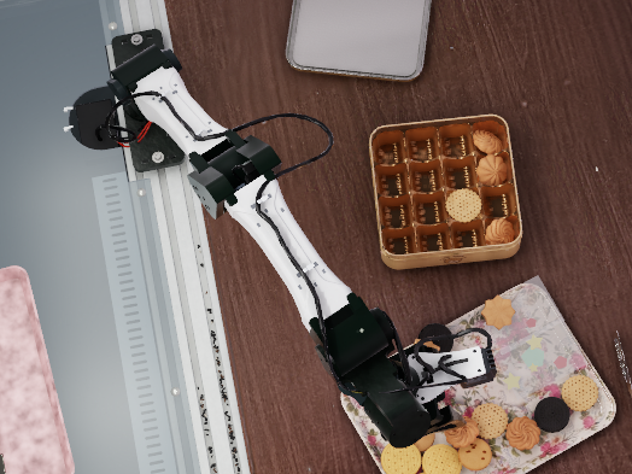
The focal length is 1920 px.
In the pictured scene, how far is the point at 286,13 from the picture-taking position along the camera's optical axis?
2649mm

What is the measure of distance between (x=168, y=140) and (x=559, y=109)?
20.72 inches

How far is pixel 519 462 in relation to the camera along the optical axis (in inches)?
95.20

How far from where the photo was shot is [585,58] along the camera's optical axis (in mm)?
2605

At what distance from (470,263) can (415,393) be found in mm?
285

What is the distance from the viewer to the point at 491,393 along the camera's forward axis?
96.48 inches

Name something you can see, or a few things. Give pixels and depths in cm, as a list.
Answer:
- pink tray (13, 353): 249.6 cm
- floral tray (505, 466): 241.8 cm

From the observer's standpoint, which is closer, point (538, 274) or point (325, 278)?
point (325, 278)

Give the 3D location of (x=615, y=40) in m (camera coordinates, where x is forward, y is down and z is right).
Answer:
(2.612, -0.267, 0.408)

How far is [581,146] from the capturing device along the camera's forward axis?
2.562 meters

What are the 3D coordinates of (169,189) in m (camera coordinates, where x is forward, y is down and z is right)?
(2.570, -0.063, -0.196)

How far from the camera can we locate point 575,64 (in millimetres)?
2603

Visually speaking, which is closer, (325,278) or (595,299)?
(325,278)

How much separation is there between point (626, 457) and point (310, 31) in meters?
0.721

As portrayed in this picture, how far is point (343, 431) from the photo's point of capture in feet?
8.030

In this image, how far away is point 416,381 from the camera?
229.1 centimetres

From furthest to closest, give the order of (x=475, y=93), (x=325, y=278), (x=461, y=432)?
(x=475, y=93) > (x=461, y=432) > (x=325, y=278)

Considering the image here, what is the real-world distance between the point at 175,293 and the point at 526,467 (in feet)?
1.676
